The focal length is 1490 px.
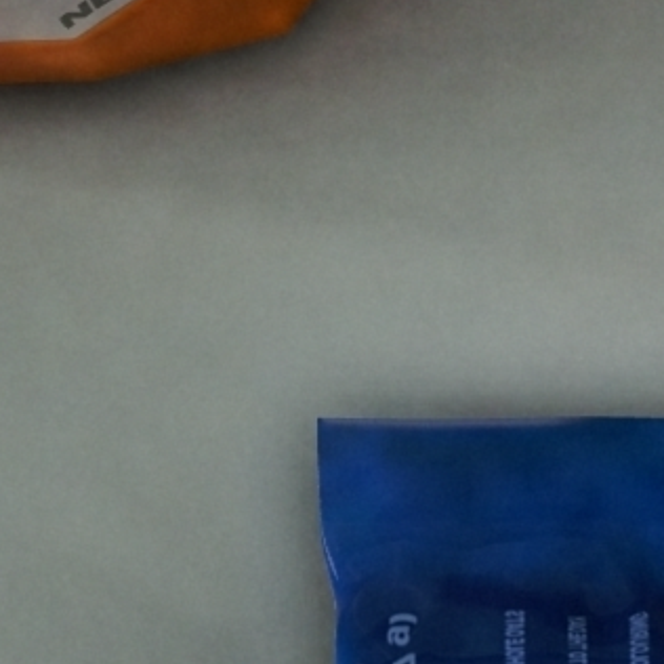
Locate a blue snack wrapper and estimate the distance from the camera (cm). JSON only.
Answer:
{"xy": [541, 633], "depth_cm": 13.7}

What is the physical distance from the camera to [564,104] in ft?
0.555

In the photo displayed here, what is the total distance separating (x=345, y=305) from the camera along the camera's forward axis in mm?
167

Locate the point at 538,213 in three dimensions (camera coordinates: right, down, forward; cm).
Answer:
(2.3, -1.3, 16.7)

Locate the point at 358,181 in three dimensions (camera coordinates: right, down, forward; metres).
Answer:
(0.003, -0.017, 0.170)

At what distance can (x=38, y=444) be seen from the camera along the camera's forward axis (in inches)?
6.60

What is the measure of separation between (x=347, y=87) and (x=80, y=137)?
31mm

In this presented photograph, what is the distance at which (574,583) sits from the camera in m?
0.142

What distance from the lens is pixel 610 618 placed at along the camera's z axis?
0.139 m

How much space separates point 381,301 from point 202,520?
0.101ft

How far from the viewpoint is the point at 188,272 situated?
0.170 m

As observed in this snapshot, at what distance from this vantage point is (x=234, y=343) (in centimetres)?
16.8

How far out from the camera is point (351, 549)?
0.149 metres
